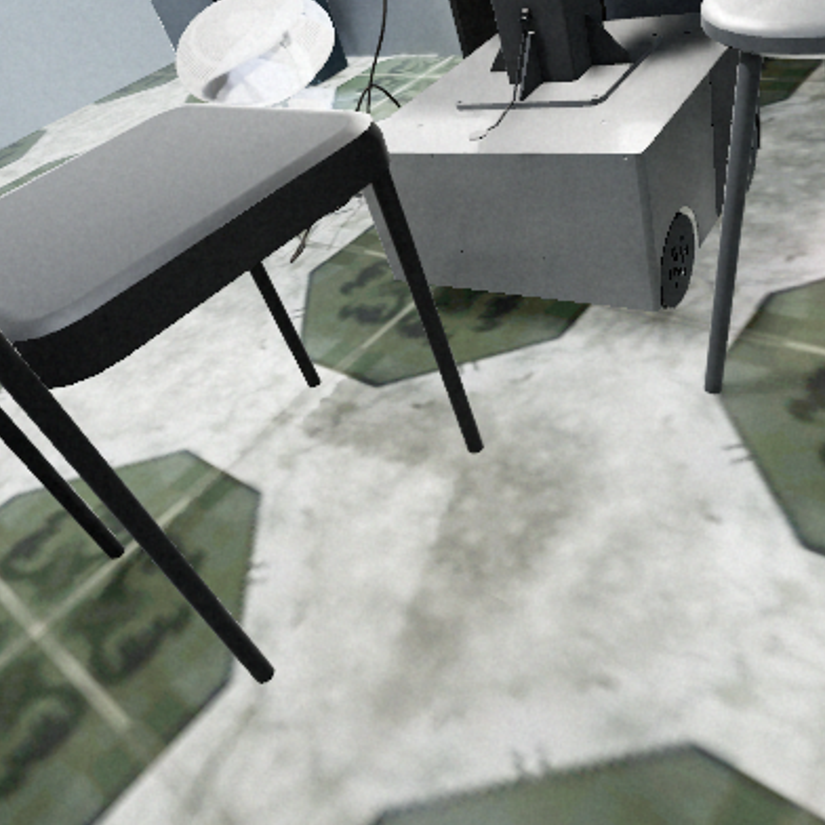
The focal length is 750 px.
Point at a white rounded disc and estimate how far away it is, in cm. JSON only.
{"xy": [295, 38], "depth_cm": 206.2}
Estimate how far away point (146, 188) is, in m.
0.751
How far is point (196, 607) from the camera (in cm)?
75.3
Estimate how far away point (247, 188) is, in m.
0.681
